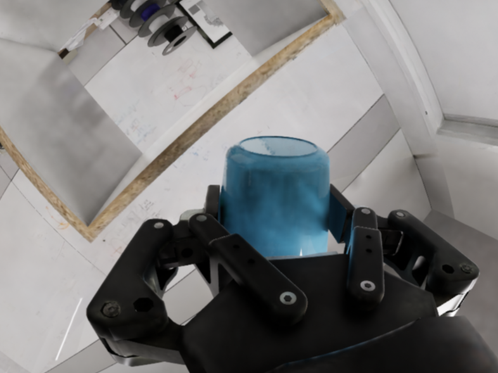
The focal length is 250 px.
Along the gripper's pointing direction, the white shelf cabinet seen at <71, 138> lies ahead of the fingertips by 5.0 inches.
Measured in the wrist cam image, the white shelf cabinet seen at <71, 138>'s vertical distance from the end effector's aim line is 0.5 inches up.
To be in line with the white shelf cabinet seen at <71, 138>, the fingertips should slide 8.7 inches to the left.
